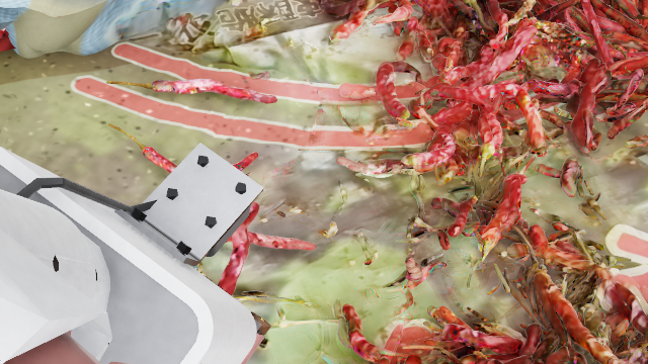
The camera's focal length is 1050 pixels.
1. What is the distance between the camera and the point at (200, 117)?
That's 29.4 inches.
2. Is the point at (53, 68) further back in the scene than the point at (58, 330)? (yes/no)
yes
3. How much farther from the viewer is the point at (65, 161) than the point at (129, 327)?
About 17.6 inches further away.
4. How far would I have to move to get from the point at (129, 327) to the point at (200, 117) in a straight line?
Somewhere around 19.3 inches.
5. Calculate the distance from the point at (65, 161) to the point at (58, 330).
Around 23.6 inches.
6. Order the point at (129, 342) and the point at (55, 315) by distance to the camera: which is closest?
The point at (55, 315) is in front.
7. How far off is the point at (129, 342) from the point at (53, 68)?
About 21.6 inches.
